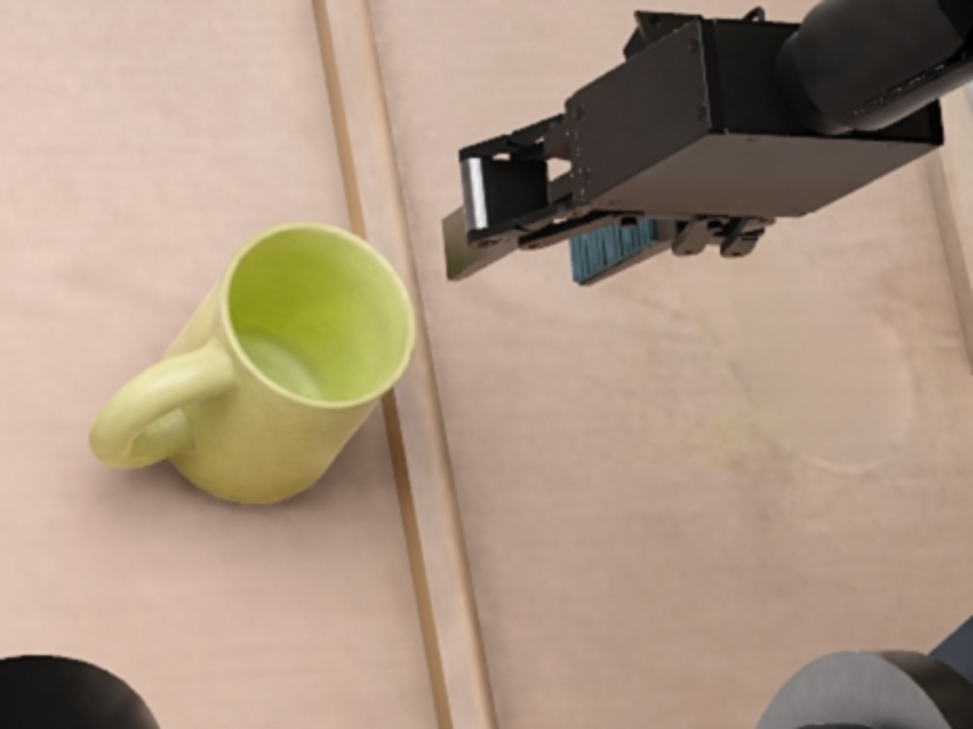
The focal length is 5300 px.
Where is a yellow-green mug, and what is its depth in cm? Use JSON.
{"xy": [295, 378], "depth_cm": 208.3}
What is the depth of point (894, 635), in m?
2.14
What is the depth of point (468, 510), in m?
2.09
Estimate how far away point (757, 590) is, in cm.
212.2
